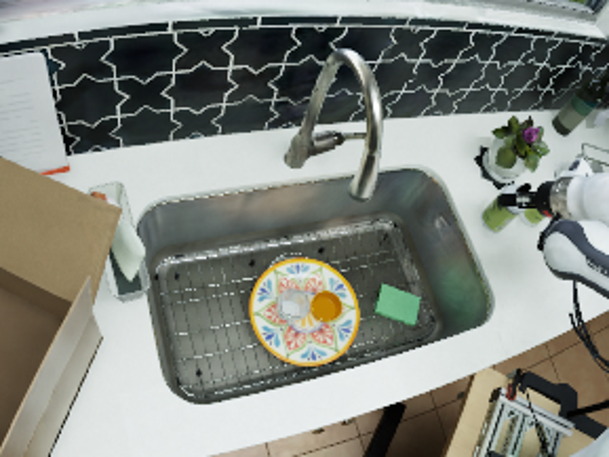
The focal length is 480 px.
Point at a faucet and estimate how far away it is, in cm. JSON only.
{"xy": [365, 177], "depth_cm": 72.2}
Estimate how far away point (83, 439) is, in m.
0.71
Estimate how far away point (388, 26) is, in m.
0.87
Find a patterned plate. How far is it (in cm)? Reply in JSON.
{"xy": [300, 335], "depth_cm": 108.3}
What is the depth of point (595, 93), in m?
1.13
